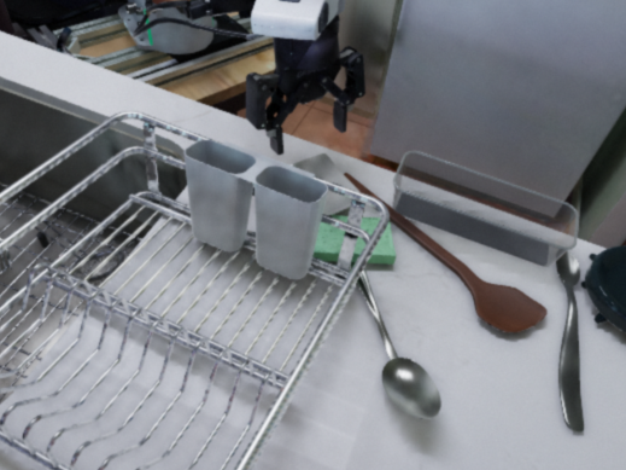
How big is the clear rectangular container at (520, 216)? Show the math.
Real size ≈ 23.9 cm
Opposite edges: (393, 179), (576, 242)
Size in pixels = √((576 − 393)² + (242 − 179)²) = 194 px
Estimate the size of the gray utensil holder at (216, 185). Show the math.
Real size ≈ 15.0 cm
Opposite edges: (187, 182), (318, 232)
Size in pixels = √((318 − 187)² + (232 − 182)²) = 140 px
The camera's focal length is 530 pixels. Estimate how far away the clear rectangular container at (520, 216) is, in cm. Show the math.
Distance = focal length × real size ÷ size in pixels = 530 × 23.9 ÷ 194 = 65.3 cm
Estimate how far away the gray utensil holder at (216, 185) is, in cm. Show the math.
Distance = focal length × real size ÷ size in pixels = 530 × 15.0 ÷ 140 = 56.8 cm
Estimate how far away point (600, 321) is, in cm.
63.0
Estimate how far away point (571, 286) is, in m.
0.658
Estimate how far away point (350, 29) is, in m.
1.980
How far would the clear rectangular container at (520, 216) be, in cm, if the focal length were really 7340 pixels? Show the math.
Distance = focal length × real size ÷ size in pixels = 7340 × 23.9 ÷ 194 = 904.3 cm
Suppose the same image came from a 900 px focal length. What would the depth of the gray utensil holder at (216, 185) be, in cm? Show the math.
Distance = focal length × real size ÷ size in pixels = 900 × 15.0 ÷ 140 = 96.4 cm
